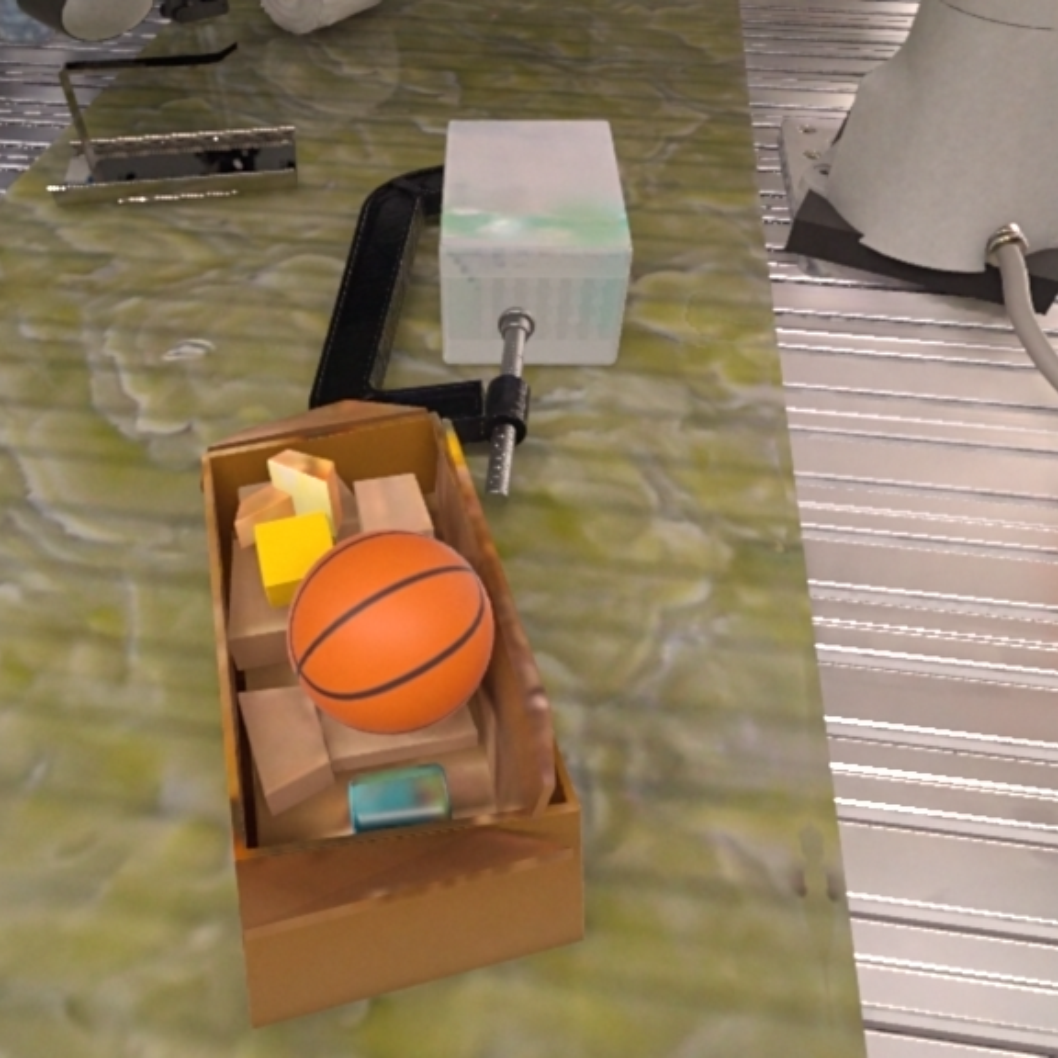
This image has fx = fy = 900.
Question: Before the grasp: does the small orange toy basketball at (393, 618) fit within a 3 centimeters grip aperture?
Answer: No.

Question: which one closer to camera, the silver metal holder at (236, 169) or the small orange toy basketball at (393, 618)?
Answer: small orange toy basketball

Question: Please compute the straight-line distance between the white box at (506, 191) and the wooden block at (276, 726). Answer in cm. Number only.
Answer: 39.1

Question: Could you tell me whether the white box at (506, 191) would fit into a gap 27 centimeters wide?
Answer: Yes.

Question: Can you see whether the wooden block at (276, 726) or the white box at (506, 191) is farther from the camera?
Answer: white box

